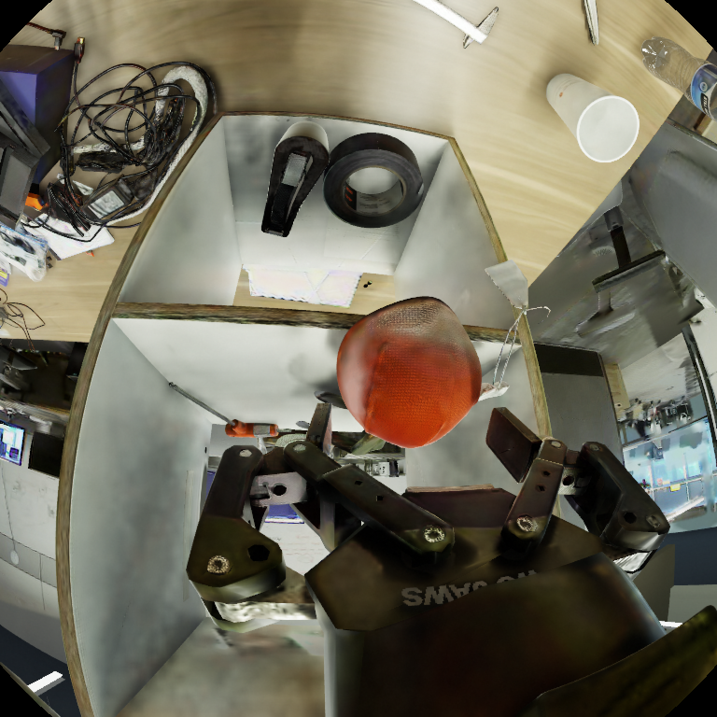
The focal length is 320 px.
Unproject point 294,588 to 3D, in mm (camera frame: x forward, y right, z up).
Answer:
(64, -15, -56)

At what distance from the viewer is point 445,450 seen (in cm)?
32.9

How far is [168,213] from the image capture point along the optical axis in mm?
233

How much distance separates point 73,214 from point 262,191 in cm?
35.9

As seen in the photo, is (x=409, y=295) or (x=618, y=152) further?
(x=409, y=295)

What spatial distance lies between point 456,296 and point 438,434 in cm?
20.9

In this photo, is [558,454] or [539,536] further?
[558,454]

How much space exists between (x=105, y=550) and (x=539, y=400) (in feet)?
1.03

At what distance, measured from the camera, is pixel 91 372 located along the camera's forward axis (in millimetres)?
154

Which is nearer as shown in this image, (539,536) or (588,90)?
(539,536)

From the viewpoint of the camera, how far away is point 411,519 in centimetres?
7.3

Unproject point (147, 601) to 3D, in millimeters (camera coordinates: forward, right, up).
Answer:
(179, -180, -207)

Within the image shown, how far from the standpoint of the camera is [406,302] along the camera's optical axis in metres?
0.17

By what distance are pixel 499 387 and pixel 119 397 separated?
255 millimetres

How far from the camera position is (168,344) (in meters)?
0.21

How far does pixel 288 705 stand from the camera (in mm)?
148

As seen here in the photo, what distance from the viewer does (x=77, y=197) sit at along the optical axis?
34.5 centimetres
